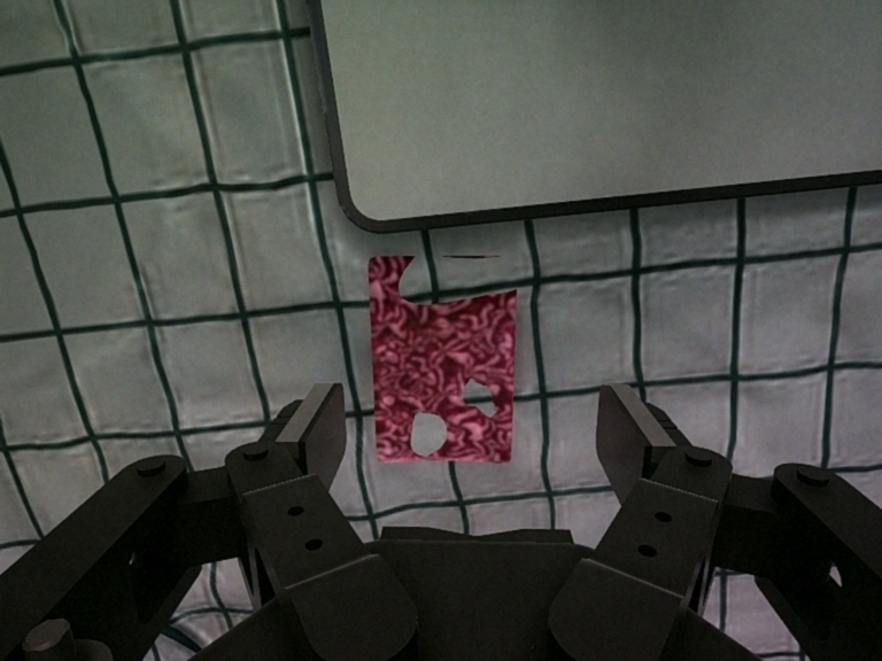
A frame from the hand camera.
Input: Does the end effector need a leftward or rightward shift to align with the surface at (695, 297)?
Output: right
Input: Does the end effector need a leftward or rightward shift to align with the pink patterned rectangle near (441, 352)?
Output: left
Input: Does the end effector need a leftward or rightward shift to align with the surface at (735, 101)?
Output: right
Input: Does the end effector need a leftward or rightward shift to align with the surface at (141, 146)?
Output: left
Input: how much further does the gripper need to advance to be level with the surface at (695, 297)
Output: 0.064 meters
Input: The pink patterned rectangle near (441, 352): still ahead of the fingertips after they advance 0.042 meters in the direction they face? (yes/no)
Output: yes
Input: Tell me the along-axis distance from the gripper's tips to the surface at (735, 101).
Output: 0.057 meters
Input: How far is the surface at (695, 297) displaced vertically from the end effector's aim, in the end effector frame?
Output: 0.020 meters up
